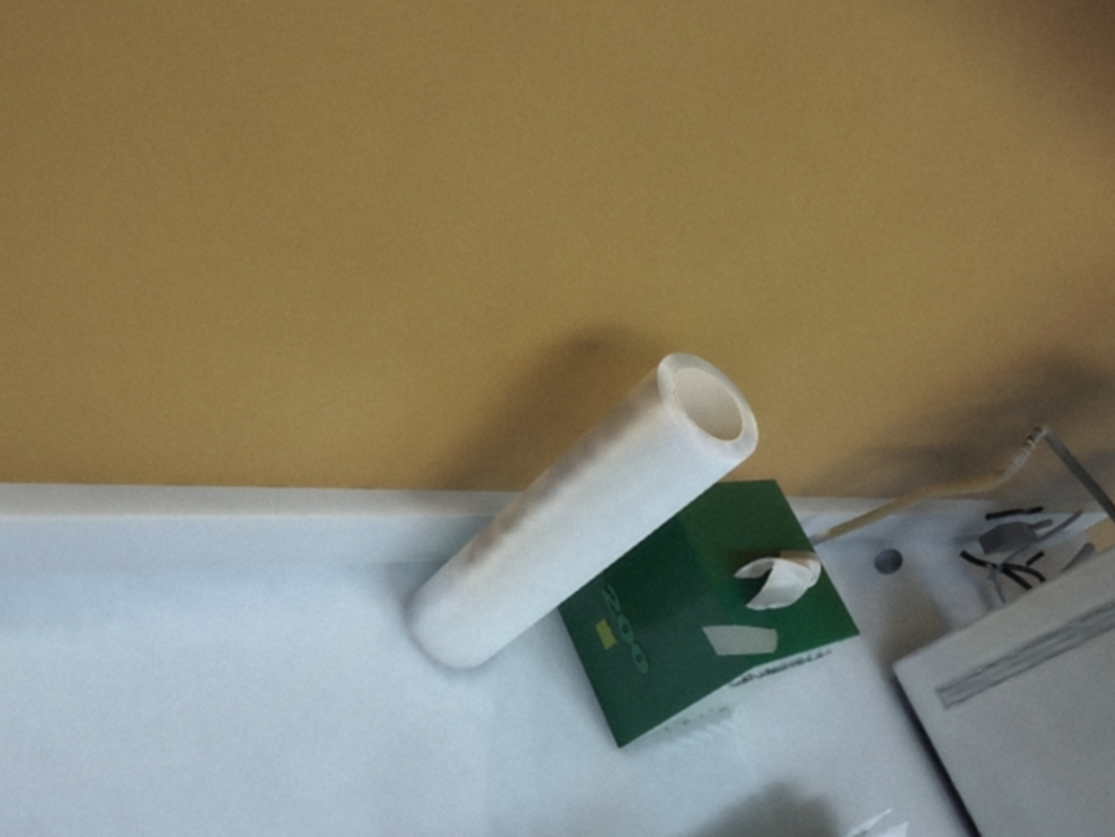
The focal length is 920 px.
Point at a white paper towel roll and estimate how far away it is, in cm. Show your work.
Position in the image: (528, 568)
Endpoints: (539, 475), (617, 558)
Size in the image = √((617 - 539)² + (558 - 475)²) = 114 px
True size ≈ 5.4 cm
Depth = focal length × true size / size in the image = 920 × 5.4 / 114 = 43.6 cm
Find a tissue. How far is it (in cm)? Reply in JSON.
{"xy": [802, 570], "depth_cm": 49.6}
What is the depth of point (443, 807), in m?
0.459
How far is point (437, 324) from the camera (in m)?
0.379
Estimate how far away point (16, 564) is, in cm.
38.8
